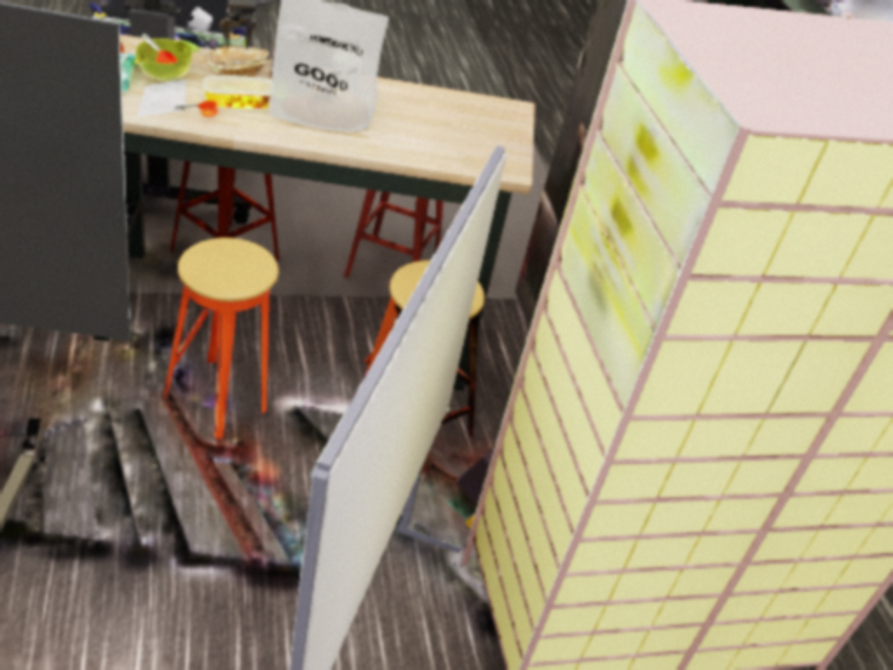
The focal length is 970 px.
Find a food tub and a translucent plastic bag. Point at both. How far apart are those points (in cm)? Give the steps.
Food tub: pixel (246, 96), depth ≈ 321.6 cm
Translucent plastic bag: pixel (314, 58), depth ≈ 311.0 cm
Offset across the image ≈ 25.8 cm
Depth offset = 321.6 - 311.0 = 10.6 cm
Distance = √(offset across the image² + depth offset²) = √(25.8² + 10.6²) = 27.9 cm
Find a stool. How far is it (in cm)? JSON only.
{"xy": [206, 266], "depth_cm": 308.6}
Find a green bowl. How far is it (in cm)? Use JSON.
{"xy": [178, 70], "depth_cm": 325.6}
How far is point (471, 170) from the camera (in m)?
3.206
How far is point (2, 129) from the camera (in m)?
2.174
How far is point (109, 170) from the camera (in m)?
2.238
